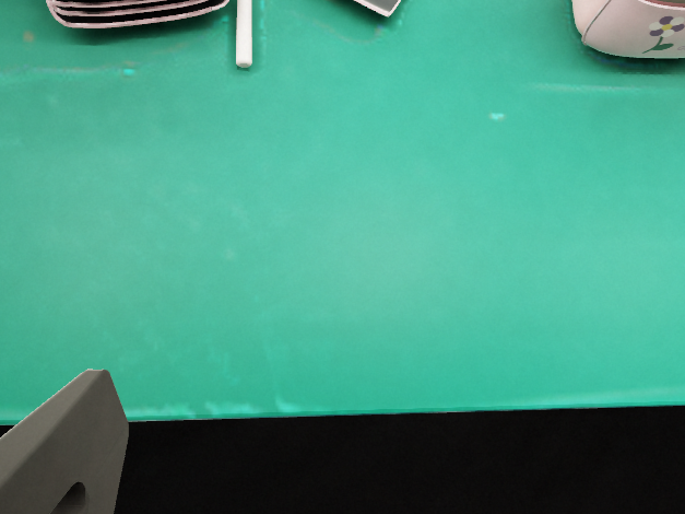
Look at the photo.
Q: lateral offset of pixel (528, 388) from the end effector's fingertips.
right: 6 centimeters
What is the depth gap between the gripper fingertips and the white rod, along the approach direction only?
32 centimeters
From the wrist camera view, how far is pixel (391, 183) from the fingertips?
33 centimeters
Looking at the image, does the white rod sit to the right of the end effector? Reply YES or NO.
NO
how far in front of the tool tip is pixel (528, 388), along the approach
20 centimeters
